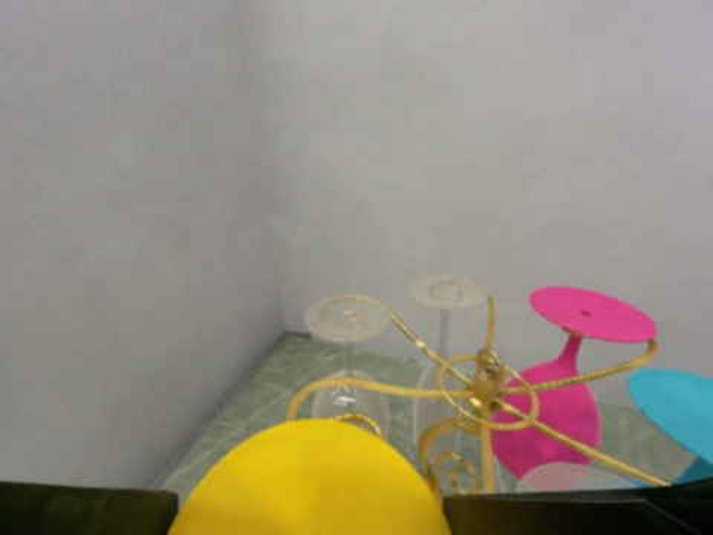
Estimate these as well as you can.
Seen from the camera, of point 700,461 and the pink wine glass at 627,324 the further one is the pink wine glass at 627,324.
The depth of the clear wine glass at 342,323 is 219 mm.
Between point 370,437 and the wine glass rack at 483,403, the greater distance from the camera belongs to the wine glass rack at 483,403.
